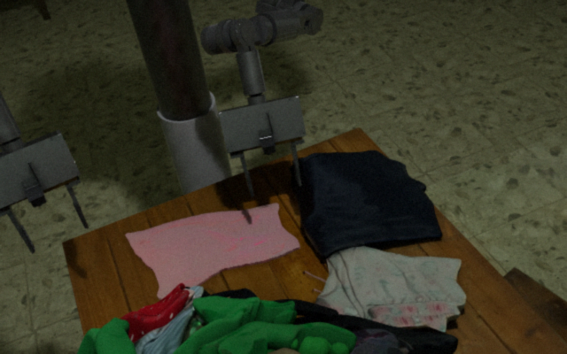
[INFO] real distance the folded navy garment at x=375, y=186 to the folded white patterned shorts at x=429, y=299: 0.31 meters
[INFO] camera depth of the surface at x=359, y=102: 2.97 meters
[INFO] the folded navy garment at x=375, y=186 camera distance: 1.28 meters
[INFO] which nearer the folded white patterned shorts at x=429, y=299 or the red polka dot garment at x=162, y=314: The red polka dot garment
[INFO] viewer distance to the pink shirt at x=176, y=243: 1.27 meters
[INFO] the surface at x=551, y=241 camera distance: 2.18 meters
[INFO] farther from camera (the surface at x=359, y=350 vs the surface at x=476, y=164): The surface at x=476, y=164
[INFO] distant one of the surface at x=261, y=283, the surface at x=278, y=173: The surface at x=278, y=173
